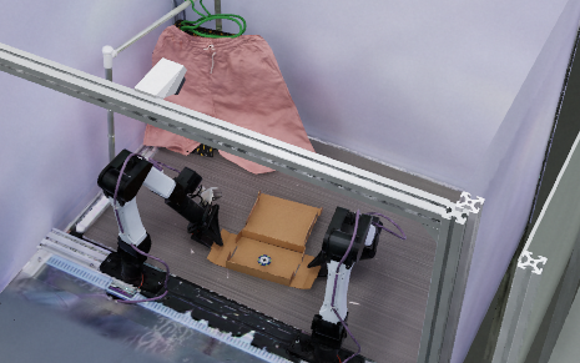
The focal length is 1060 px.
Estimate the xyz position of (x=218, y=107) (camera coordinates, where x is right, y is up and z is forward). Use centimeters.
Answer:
(-22.3, 23.1, 330.7)

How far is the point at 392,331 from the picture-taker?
2.888m

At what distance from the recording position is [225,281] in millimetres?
2999

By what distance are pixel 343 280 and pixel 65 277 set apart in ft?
2.815

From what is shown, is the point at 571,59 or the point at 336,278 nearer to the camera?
the point at 336,278

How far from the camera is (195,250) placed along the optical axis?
3080 millimetres

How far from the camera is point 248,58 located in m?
3.084

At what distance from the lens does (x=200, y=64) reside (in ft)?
10.315

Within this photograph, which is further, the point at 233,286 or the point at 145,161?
the point at 233,286

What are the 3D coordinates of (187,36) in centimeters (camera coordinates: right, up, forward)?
(-29.5, 41.8, 303.5)

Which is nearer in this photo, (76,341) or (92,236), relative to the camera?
(76,341)

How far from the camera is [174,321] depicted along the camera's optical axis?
289.2cm

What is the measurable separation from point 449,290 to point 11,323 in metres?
1.414

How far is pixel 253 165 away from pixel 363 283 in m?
0.561

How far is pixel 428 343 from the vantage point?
210.5 centimetres

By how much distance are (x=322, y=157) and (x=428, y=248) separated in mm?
1233

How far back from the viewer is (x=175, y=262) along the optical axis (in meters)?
3.045
